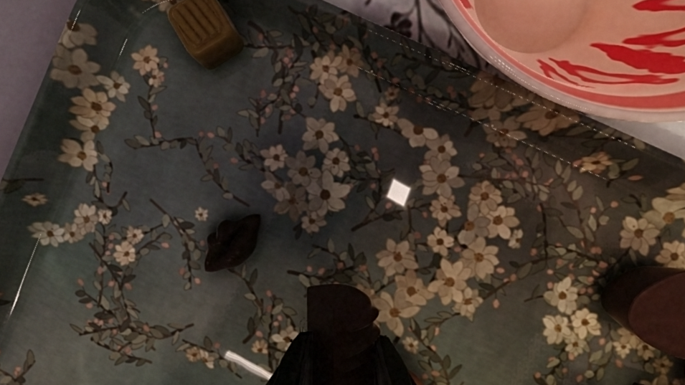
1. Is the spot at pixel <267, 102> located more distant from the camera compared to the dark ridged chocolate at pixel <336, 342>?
Yep
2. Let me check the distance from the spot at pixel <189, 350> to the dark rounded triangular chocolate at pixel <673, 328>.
About 0.195 meters, straight-line.
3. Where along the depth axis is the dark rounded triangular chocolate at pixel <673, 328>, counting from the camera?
It's 0.113 meters away.
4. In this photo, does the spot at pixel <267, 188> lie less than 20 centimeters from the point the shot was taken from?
Yep
